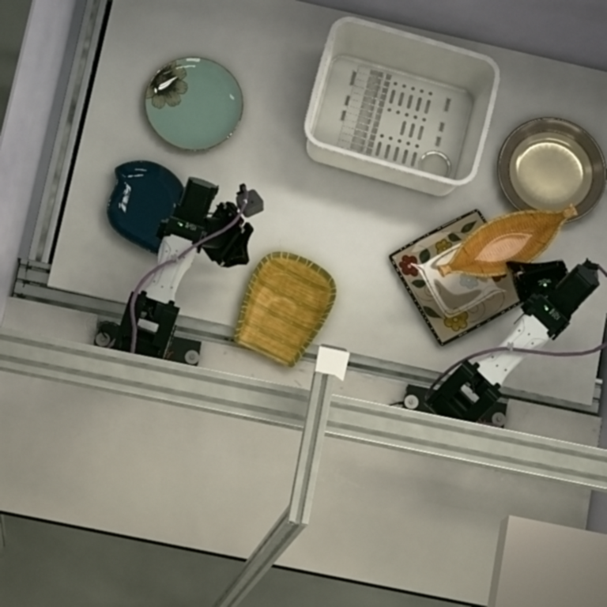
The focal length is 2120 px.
- Tell me the distance from the viewpoint to the round mint green plate at pixel (183, 107).
- The round mint green plate at pixel (183, 107) lies at roughly 4.26 metres from the camera.
- What's the depth of the spot at pixel (529, 6) in this frame?
- The spot at pixel (529, 6) has a depth from the camera of 4.16 metres.
- What's the depth to the white plastic bin at pixel (396, 77)?
- The white plastic bin at pixel (396, 77) has a depth from the camera of 4.32 metres.
- How far would I have to move to get from the spot at pixel (71, 266) to the round mint green plate at pixel (183, 107) in a straight line?
- The estimated distance from the round mint green plate at pixel (183, 107) to the spot at pixel (71, 266) is 0.40 metres.
- Out of the yellow container at pixel (285, 307) and the spot at pixel (321, 431), which one is the farther away?
- Comparing the spot at pixel (321, 431) and the yellow container at pixel (285, 307), the more distant object is the yellow container at pixel (285, 307).
